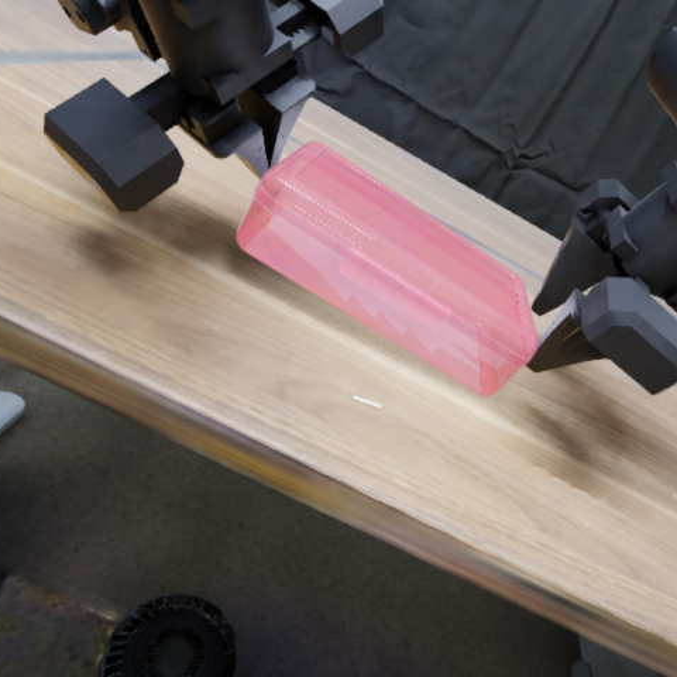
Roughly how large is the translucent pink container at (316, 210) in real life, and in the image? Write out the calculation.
Physical size ≈ 19.8 cm
Edge pixels: (258, 182), (535, 352)
Apparent size = √((535 - 258)² + (352 - 182)²) = 325 px
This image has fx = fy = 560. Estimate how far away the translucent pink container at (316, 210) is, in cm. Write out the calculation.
Depth = focal length · physical size / apparent size = 560 · 19.8 / 325 = 34.1 cm
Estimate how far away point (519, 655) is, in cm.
133.5
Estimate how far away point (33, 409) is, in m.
1.22
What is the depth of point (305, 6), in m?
0.31
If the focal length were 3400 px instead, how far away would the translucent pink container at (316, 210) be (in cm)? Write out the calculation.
Depth = focal length · physical size / apparent size = 3400 · 19.8 / 325 = 207.1 cm
